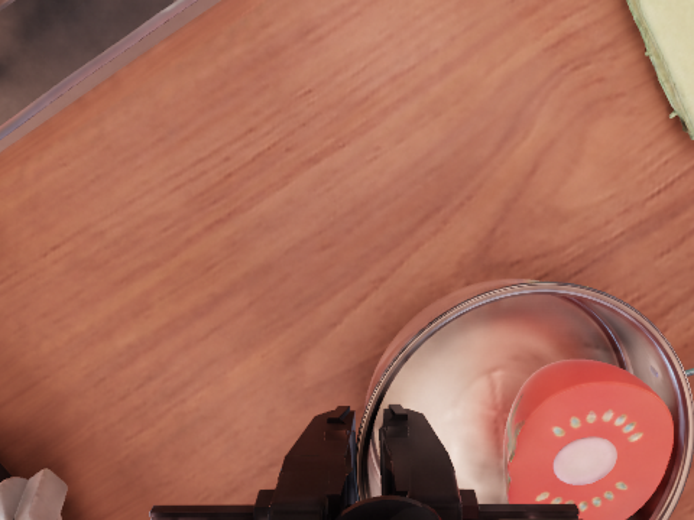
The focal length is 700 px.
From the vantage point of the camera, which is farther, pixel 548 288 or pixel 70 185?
pixel 70 185

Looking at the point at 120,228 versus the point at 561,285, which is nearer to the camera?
the point at 561,285

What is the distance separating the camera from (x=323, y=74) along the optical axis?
0.742 ft

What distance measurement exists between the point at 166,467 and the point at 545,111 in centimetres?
17.7

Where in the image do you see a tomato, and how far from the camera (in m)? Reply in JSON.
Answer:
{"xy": [620, 454], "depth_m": 0.193}

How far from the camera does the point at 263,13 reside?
22.2 centimetres

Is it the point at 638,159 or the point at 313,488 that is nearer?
the point at 313,488

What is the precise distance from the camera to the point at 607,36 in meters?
0.231

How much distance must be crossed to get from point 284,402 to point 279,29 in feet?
0.405

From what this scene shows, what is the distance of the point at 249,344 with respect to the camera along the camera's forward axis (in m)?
0.240

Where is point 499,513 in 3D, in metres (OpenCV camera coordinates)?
(0.035, 0.058, 0.159)

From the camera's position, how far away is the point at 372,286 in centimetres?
24.0

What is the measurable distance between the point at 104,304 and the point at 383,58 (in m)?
0.120

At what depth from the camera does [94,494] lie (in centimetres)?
24.4

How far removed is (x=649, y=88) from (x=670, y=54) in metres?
0.014

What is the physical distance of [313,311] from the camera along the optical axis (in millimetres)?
239

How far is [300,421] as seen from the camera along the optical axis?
0.246m

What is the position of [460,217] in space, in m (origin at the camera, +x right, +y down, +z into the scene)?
(0.039, -0.015, 0.238)
